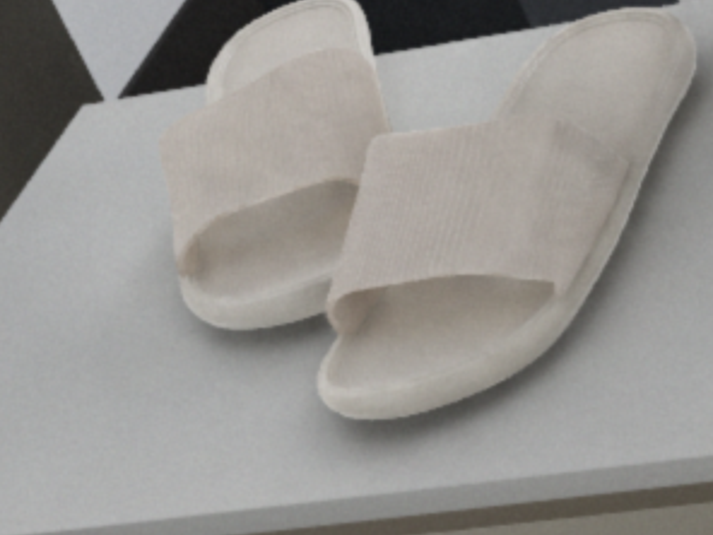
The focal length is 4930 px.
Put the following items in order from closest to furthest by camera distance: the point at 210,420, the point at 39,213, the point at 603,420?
the point at 603,420 < the point at 210,420 < the point at 39,213

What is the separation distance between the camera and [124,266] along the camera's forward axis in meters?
2.01

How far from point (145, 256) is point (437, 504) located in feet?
0.92

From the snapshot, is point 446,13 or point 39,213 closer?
point 39,213

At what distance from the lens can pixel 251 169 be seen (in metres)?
1.94

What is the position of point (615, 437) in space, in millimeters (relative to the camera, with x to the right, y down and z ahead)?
(92, 60, 1746)

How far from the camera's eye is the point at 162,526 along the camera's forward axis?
183.2cm

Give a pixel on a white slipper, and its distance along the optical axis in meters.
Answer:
(564, 184), 1.834 meters

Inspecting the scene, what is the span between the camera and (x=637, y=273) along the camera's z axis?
1.84m

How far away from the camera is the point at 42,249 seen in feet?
6.75

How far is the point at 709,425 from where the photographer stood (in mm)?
1726

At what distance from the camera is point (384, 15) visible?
2.45 meters

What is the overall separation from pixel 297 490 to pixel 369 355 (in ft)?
0.21

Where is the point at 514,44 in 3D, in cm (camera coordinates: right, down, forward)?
(6.5, -9.2, 203.5)

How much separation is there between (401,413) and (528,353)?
5.2cm

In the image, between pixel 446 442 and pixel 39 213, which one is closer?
pixel 446 442

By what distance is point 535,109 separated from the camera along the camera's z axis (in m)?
1.95

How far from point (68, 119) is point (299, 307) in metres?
0.62
